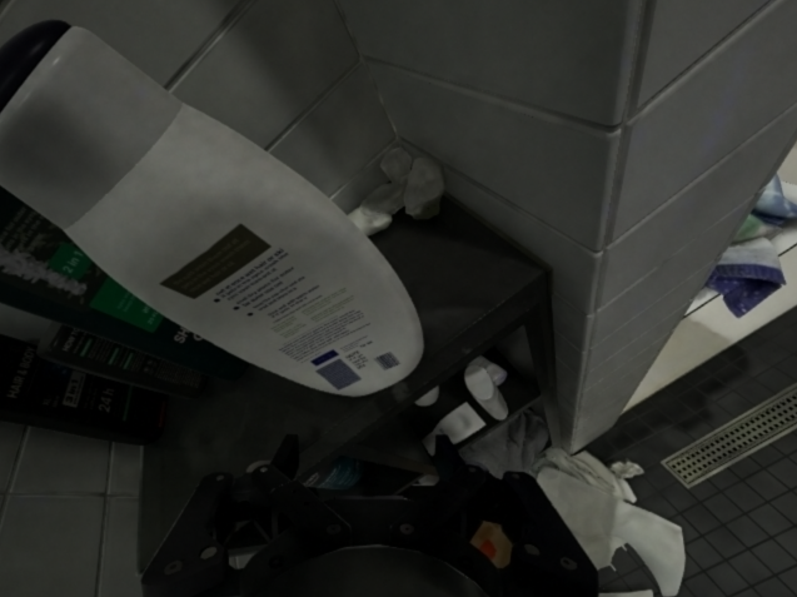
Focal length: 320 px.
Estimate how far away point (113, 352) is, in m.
0.285
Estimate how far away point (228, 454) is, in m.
0.300
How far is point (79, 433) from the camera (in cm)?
31.6
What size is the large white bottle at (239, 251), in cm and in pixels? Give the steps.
True size ≈ 18.4 cm
Opposite edges: (128, 172), (409, 372)
Apparent size = sqrt((409 - 128)^2 + (372 - 172)^2) = 345 px
